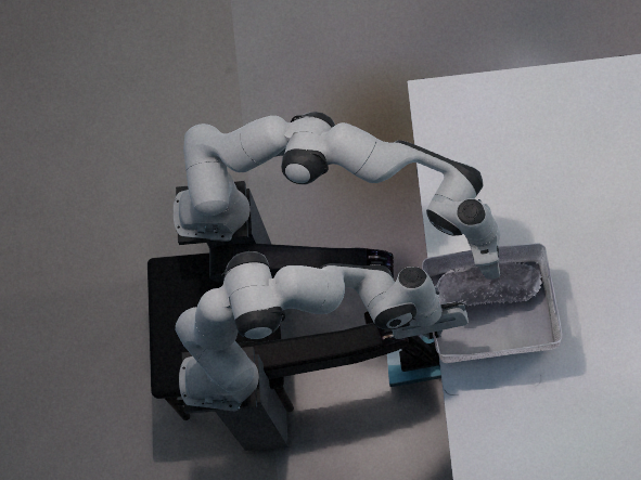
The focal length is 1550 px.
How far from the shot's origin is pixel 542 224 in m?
4.350

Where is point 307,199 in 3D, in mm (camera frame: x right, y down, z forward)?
(-44, -136, 5247)

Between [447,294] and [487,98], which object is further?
[487,98]

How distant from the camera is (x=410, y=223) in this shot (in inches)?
204.18

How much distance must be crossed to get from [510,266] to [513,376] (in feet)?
0.997

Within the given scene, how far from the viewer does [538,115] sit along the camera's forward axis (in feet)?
14.611

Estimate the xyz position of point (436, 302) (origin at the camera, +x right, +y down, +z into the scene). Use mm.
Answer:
(298, 162, 3978)

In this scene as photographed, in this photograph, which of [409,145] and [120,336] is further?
[120,336]

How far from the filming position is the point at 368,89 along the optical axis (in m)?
5.353

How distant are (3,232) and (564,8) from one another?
208.0 cm

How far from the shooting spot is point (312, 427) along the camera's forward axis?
5.001 meters

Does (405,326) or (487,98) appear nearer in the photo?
(405,326)

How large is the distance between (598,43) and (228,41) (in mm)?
1283

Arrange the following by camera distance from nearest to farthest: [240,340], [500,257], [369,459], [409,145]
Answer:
[409,145] < [500,257] < [240,340] < [369,459]

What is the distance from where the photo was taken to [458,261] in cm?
423.4

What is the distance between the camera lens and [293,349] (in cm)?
450.4

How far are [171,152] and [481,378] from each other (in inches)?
63.72

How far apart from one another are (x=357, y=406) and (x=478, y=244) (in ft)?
3.789

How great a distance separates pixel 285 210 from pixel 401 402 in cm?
77.0

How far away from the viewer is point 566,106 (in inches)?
175.34

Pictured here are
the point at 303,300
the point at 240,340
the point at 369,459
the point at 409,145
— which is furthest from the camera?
the point at 369,459

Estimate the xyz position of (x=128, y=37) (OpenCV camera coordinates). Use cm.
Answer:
(-67.9, -71.7, 550.1)

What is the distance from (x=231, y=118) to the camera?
17.607ft
